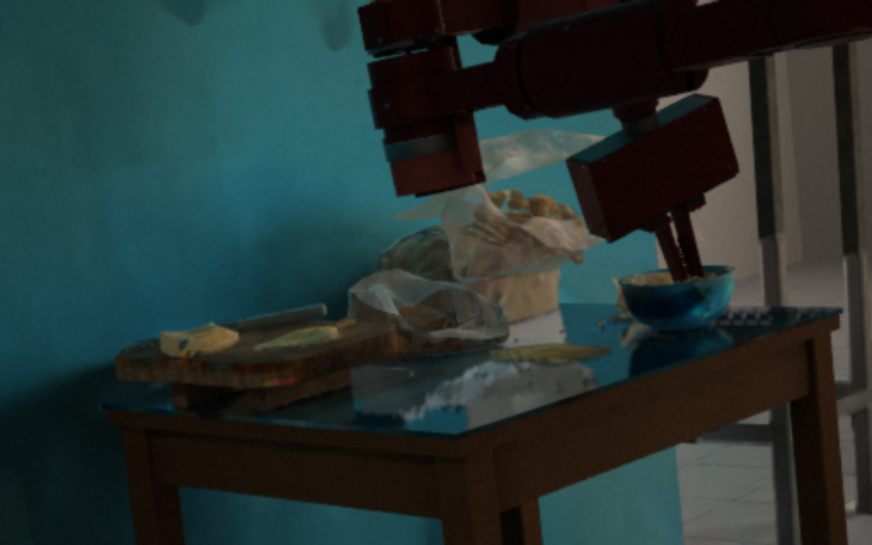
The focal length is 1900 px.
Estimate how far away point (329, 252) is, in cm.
215.0
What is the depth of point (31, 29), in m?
1.84
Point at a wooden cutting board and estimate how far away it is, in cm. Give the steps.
Location: (298, 370)
Edge pixels: (129, 381), (391, 355)
Span in the image = sqrt((391 - 129)**2 + (381 - 355)**2) = 263 px
Physical span ~ 24.5 cm
Depth = focal length * physical span / span in the image = 1900 * 24.5 / 263 = 177.0 cm
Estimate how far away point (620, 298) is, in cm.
204.9
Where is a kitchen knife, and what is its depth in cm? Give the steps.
Location: (288, 314)
Edge pixels: (236, 326), (325, 309)
Span in the image = sqrt((325 - 236)**2 + (326 - 309)**2) = 91 px
Physical span ~ 9.3 cm
Depth = focal length * physical span / span in the image = 1900 * 9.3 / 91 = 194.2 cm
